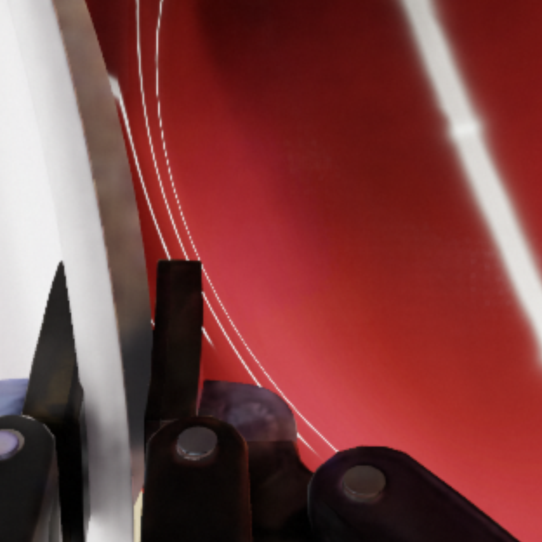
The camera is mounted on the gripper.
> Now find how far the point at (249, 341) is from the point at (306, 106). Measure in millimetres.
around 77 millimetres
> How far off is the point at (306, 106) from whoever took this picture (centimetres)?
around 25.2 centimetres
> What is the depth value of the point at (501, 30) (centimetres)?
around 20.8 centimetres
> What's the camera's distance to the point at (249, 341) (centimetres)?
around 30.6 centimetres
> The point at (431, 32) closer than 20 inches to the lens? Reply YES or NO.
YES
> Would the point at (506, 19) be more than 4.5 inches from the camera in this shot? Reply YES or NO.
YES
